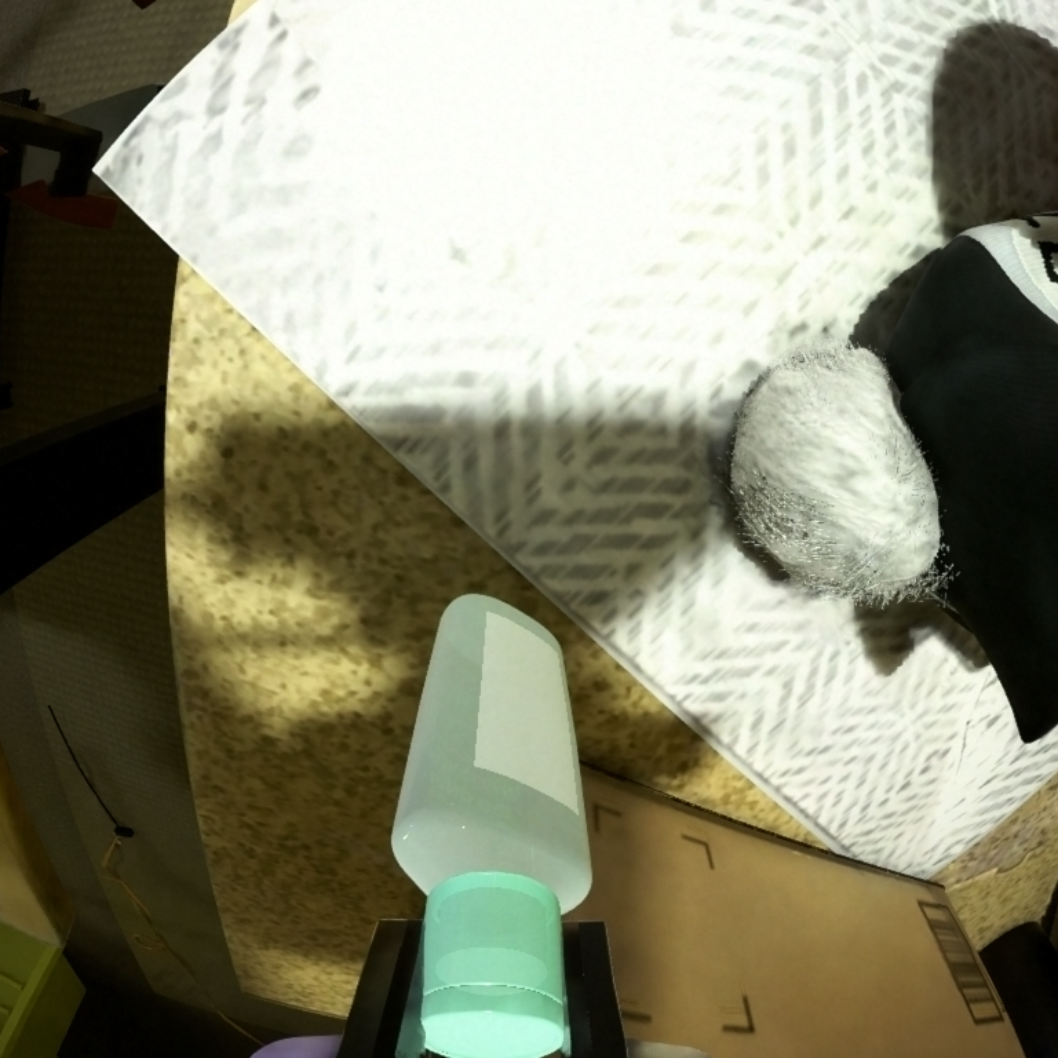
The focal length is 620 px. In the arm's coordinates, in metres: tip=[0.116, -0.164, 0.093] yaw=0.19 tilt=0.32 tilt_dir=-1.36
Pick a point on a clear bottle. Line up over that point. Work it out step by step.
Clear bottle: at (481, 736)
Spot straight below the gripper: (502, 653)
Error right in the image: about -0.002 m
Error up in the image: about 0.020 m, ignoring height (the point only appears below the landing spot because of the viewpoint)
Image right, in the arm's axes = (cos(yaw), sin(yaw)) = (cos(0.19), sin(0.19)) = (0.982, 0.189)
Image up, in the arm's axes = (-sin(yaw), cos(yaw)) = (-0.189, 0.982)
Move = error right * image right + error up * image up = -0.002 * (0.982, 0.189) + 0.020 * (-0.189, 0.982) = (-0.006, 0.019) m
Target = tip + move = (0.116, -0.164) + (-0.006, 0.019) = (0.110, -0.145) m
Length of the move = sqrt((-0.006)^2 + 0.019^2) = 0.01992 m
Lined up to begin with (within 0.02 m)? 0.01992 < 0.02, so yes
